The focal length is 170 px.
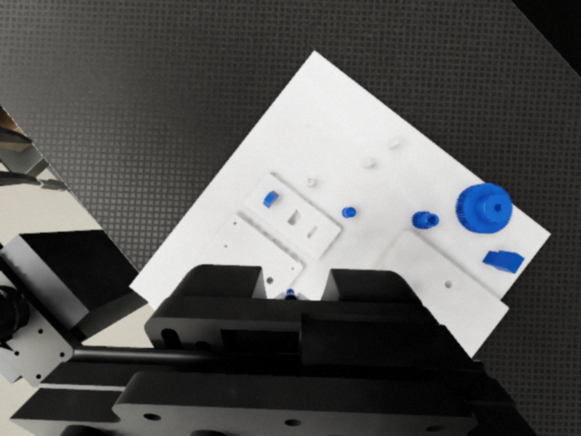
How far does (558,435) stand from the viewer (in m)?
0.225

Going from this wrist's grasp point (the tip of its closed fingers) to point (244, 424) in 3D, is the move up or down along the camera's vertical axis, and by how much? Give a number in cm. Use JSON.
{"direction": "up", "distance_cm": 3.8}

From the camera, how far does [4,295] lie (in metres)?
0.208

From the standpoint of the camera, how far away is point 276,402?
2.3 cm

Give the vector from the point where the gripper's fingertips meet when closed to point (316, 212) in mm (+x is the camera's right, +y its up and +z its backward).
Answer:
(32, 76, -62)

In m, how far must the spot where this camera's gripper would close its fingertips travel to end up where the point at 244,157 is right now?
0.172

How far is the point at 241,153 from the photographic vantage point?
0.723 feet

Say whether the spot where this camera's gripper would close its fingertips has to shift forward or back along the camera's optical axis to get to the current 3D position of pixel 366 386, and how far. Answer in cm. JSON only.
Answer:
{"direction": "back", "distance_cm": 12.5}

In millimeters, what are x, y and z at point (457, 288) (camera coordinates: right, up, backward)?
(201, -84, -206)

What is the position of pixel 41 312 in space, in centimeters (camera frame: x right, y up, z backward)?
(-31.6, -11.9, -21.8)

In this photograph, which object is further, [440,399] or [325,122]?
[325,122]

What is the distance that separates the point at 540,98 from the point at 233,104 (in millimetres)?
408

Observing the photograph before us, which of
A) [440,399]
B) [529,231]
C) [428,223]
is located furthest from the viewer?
[529,231]

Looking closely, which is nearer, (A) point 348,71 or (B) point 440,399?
(B) point 440,399

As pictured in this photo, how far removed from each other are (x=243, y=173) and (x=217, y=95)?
112 millimetres

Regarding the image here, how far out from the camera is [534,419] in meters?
0.226

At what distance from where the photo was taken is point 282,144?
221 millimetres

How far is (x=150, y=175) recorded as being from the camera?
0.227m

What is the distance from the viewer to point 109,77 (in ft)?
0.747

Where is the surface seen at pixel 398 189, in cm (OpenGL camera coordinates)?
(13.9, 3.7, -22.0)

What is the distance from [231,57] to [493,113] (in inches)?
13.96

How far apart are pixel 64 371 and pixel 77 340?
337 millimetres

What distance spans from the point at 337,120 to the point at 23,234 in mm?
445

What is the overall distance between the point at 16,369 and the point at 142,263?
7.81 inches

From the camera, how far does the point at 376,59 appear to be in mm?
229

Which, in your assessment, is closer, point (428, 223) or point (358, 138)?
point (428, 223)

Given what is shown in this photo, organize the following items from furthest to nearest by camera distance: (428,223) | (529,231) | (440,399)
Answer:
(529,231) > (428,223) > (440,399)
